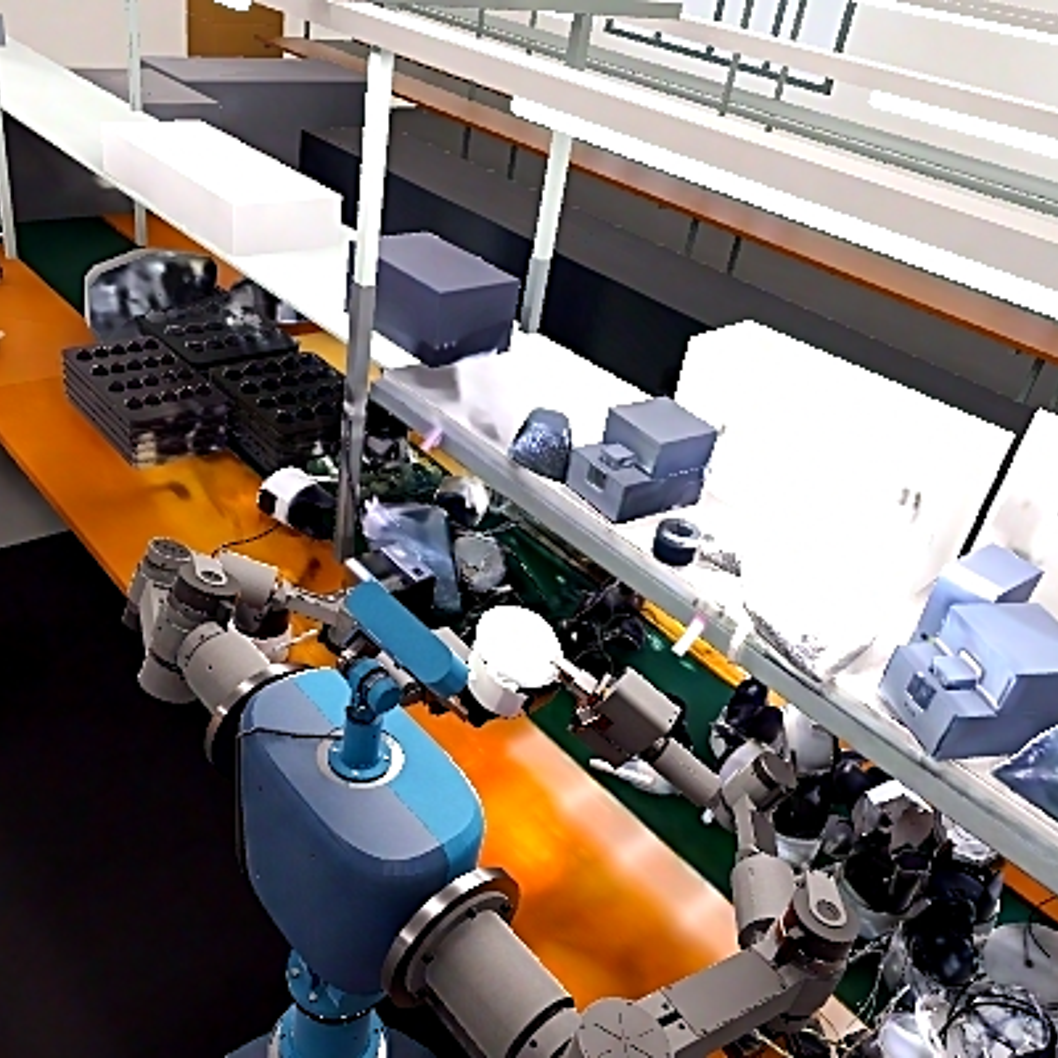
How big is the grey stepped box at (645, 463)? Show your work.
Actual size ≈ 18.6 cm
Endpoints: (603, 435), (699, 499)
Apparent size = √((699 - 603)² + (499 - 435)²) = 115 px
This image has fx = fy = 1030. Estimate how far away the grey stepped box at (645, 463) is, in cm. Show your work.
Distance = focal length · actual size / apparent size = 1030 · 18.6 / 115 = 166.6 cm
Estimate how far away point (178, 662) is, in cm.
132.3
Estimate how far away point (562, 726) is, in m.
1.831
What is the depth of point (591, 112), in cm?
118.6
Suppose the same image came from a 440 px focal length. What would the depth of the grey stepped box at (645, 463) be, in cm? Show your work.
Distance = focal length · actual size / apparent size = 440 · 18.6 / 115 = 71.2 cm
